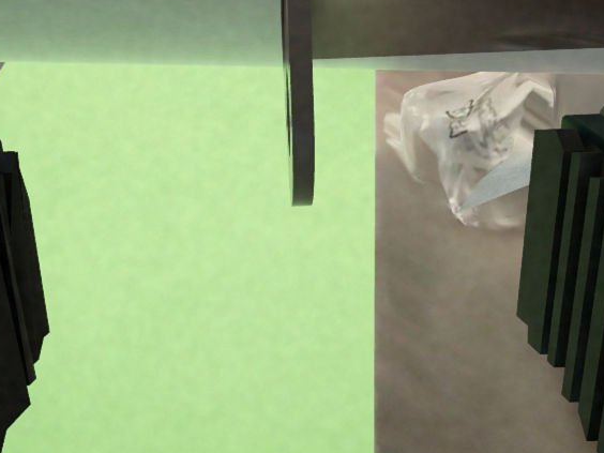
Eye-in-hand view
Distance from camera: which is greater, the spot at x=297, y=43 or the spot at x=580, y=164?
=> spot at x=297, y=43
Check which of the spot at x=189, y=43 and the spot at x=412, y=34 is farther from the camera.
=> spot at x=189, y=43
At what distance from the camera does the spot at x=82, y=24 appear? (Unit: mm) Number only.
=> 131
